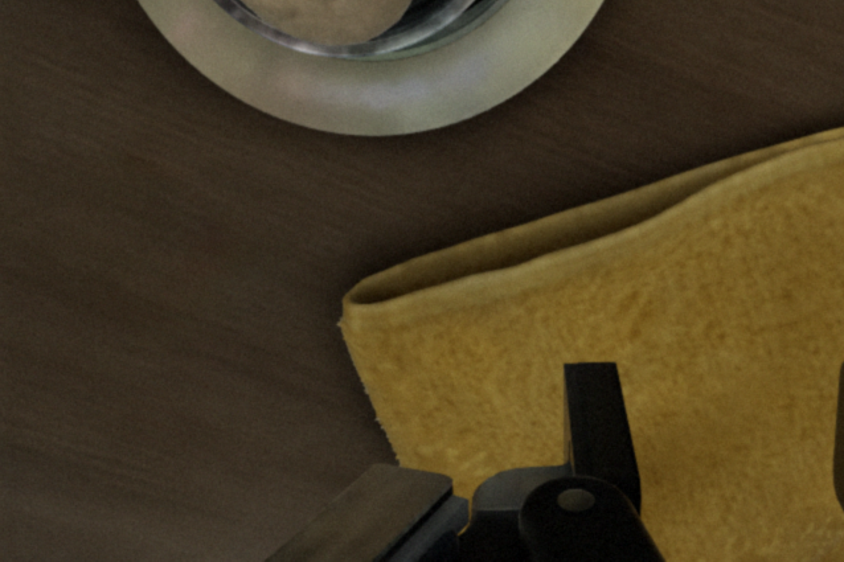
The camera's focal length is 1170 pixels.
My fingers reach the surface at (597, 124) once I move 0.4 inches left, 0.7 inches up and 5.0 inches forward.
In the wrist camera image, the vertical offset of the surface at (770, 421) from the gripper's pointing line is 2.0 inches down.
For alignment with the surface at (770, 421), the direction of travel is right.
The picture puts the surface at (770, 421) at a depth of 11.2 inches.
